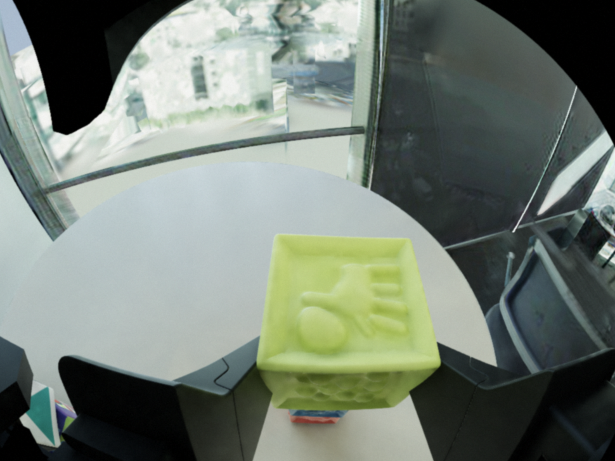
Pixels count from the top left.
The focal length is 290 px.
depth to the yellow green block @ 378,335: 8.3 cm
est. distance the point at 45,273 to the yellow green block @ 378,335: 67.8 cm
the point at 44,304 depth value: 37.7 cm
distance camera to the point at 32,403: 15.9 cm
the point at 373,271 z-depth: 9.9 cm
